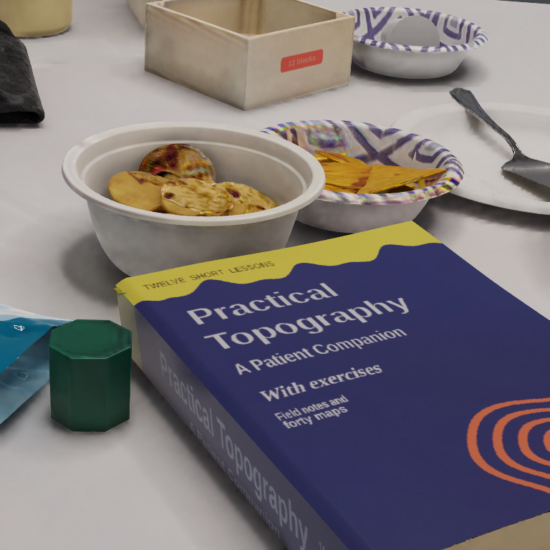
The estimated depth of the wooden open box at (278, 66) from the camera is 98 centimeters.
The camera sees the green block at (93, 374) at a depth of 54 centimeters.
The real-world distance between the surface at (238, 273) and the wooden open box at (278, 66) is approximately 41 centimeters.
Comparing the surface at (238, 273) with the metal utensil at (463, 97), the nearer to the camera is the surface at (238, 273).
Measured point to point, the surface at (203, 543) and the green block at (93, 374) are 10 centimeters apart.
